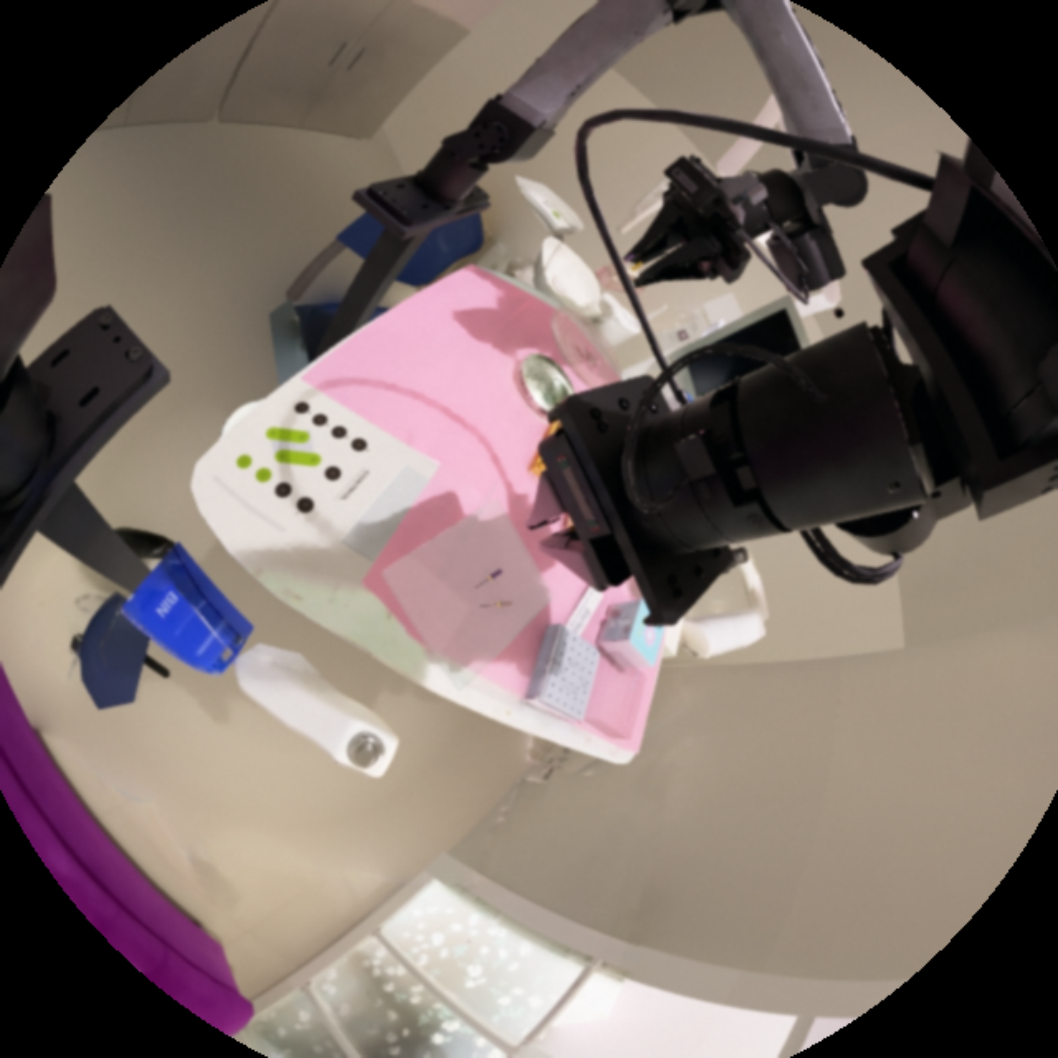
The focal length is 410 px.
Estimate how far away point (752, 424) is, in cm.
10.3
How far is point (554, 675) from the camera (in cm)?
28.1
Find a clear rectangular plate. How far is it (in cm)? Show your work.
Location: (462, 566)
Endpoints: (438, 534), (508, 644)
Span in the image = sqrt((508 - 438)^2 + (644 - 534)^2) = 130 px
Real span: about 9.1 cm
Depth = focal length * real span / span in the image = 410 * 9.1 / 130 = 28.7 cm
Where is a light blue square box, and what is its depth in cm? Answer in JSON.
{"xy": [622, 638], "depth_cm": 32.6}
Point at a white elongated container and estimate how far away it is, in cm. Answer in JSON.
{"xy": [300, 681], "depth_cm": 21.9}
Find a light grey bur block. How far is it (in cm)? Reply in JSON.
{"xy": [561, 648], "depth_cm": 29.2}
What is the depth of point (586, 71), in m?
0.198
